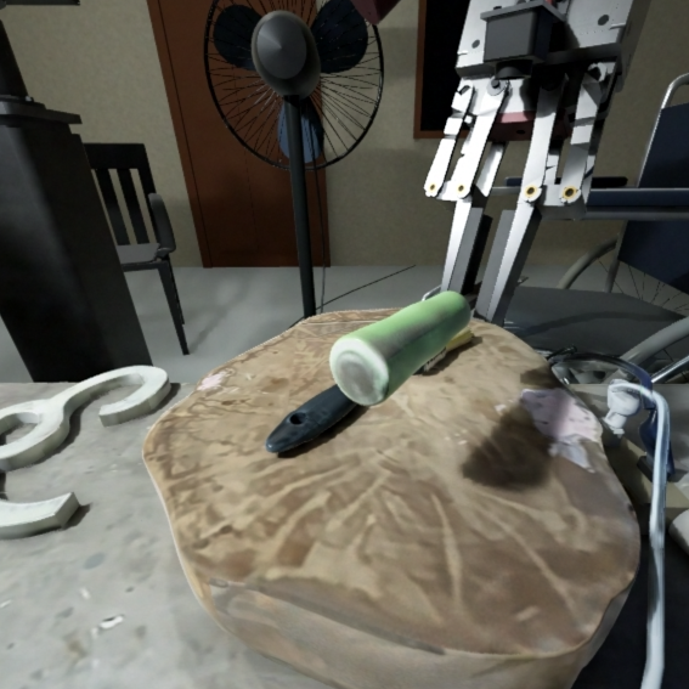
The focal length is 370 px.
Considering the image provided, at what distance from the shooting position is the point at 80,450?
1.064 ft

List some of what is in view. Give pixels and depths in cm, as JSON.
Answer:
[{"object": "black pedestal fan", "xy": [260, 46], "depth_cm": 71.1}, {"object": "cord", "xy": [650, 404], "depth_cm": 21.9}, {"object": "black chair", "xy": [131, 157], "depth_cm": 171.0}]

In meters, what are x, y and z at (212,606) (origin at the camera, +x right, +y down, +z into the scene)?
(-0.056, 0.113, 0.158)

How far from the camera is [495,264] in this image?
0.674ft

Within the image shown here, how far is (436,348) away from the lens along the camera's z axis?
17.0 centimetres

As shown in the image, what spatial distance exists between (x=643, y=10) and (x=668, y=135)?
0.947 m

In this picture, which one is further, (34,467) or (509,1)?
(34,467)

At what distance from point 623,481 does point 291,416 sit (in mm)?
217

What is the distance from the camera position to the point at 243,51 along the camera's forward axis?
869 mm

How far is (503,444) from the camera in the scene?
0.688 ft

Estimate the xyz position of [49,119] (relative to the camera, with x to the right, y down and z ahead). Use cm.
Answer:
(-47.0, -35.5, 63.6)

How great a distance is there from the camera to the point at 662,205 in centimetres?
52.1

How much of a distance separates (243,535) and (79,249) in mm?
709

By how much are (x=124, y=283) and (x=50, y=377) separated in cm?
22.7

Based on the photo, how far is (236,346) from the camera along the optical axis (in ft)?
5.774

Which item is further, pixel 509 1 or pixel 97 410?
pixel 97 410

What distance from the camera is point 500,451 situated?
0.205 metres

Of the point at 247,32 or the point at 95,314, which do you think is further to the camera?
the point at 247,32
